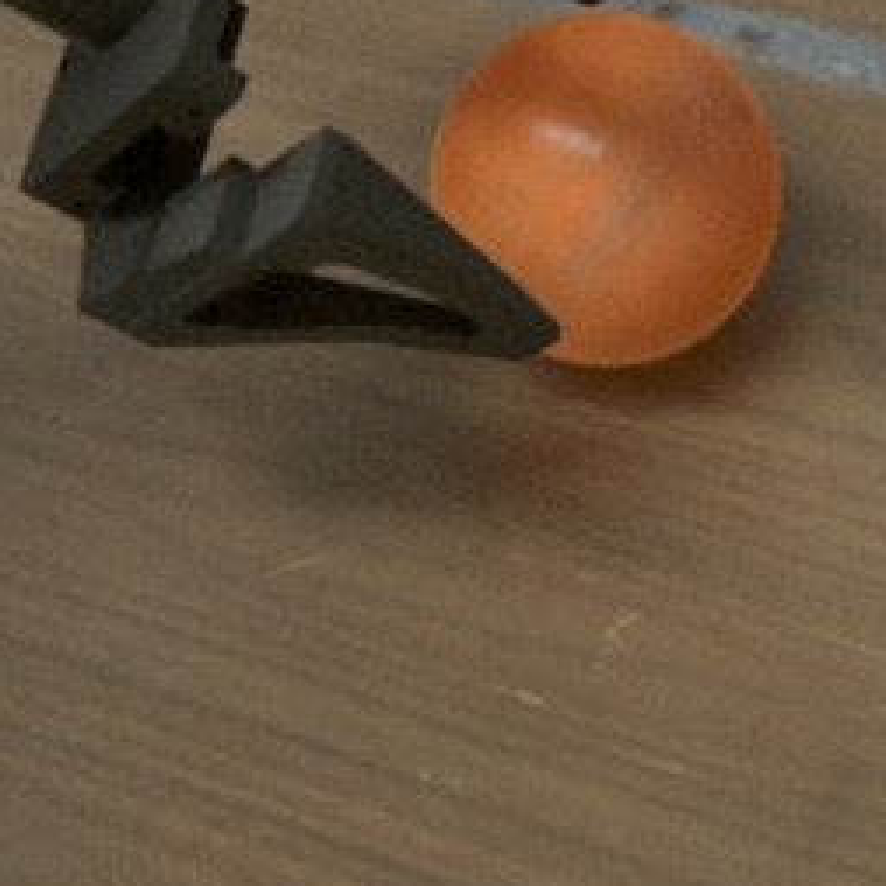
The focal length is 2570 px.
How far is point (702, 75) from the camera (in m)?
0.526
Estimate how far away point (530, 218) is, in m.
0.515
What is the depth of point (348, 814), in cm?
49.5
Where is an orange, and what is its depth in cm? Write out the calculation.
Location: (611, 232)
Opposite edges: (508, 39), (721, 321)
Size in the image = √((721 − 508)² + (321 − 39)²) = 353 px
True size ≈ 7.4 cm
Distance from the camera = focal length × true size ÷ size in the image = 2570 × 7.4 ÷ 353 = 53.9 cm
